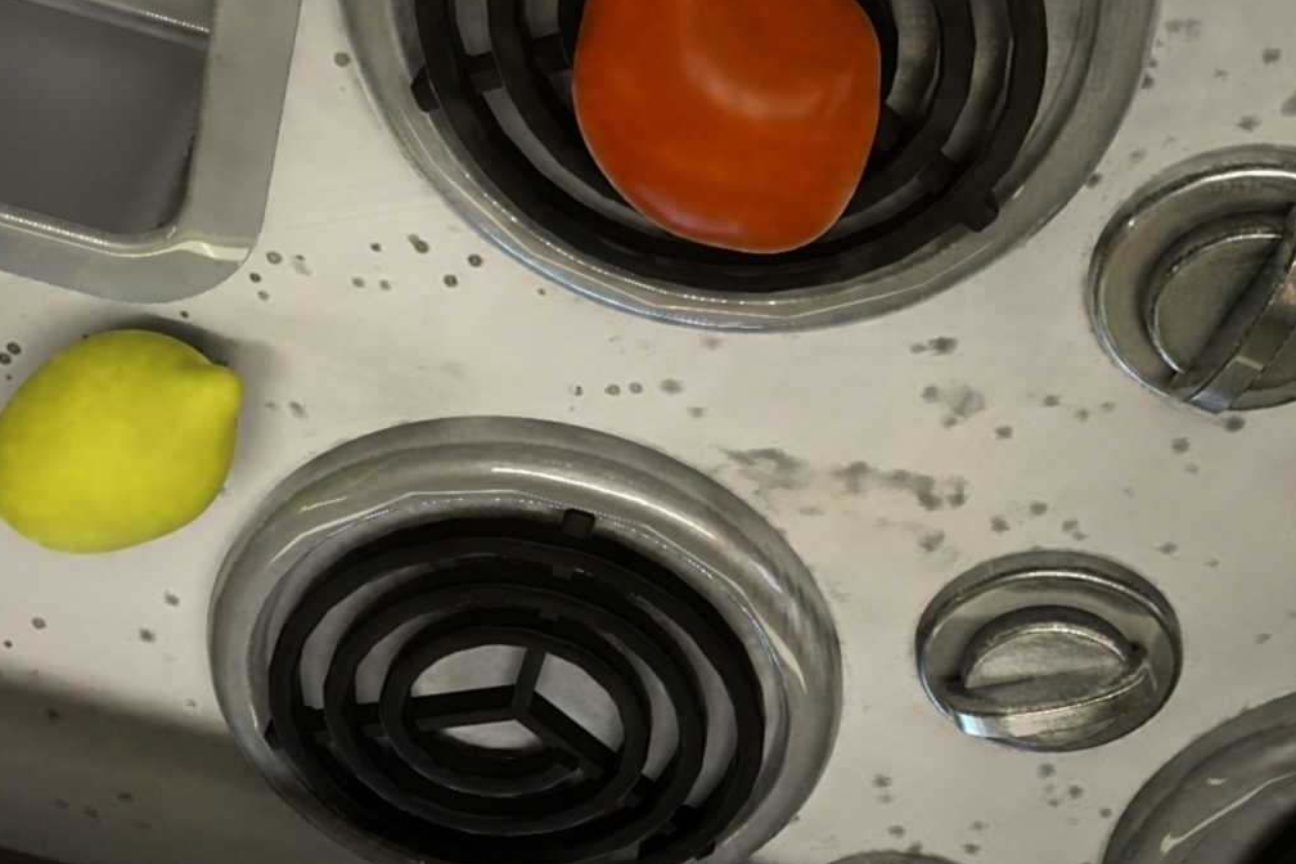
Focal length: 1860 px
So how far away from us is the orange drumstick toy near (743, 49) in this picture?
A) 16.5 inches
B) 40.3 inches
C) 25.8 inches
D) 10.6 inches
D
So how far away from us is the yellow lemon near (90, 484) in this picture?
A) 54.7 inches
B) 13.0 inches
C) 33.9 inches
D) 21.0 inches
B
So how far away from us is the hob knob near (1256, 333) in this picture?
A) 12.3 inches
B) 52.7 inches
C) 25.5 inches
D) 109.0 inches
A
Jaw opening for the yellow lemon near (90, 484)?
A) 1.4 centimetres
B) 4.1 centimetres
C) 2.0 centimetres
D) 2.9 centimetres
B
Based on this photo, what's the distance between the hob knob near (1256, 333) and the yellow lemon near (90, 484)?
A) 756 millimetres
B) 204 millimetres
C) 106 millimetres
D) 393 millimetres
B
